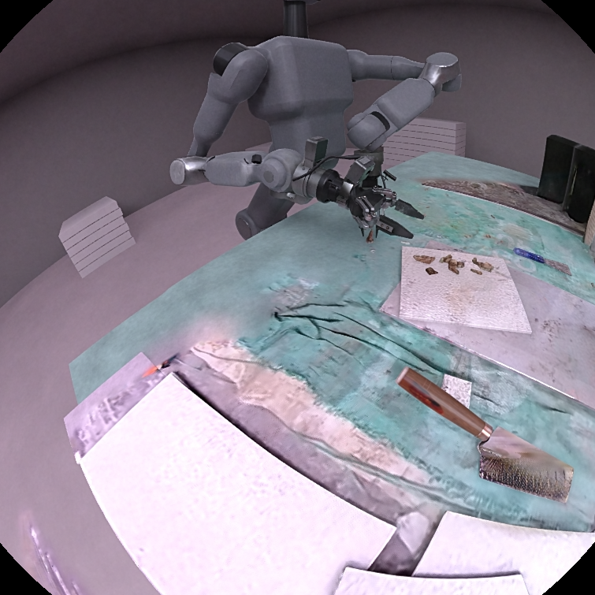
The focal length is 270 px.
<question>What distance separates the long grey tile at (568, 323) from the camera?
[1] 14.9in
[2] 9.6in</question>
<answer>1</answer>
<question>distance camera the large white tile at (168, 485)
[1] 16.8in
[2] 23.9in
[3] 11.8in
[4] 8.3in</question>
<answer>3</answer>
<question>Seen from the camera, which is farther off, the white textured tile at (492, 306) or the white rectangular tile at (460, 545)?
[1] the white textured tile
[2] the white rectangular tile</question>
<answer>1</answer>
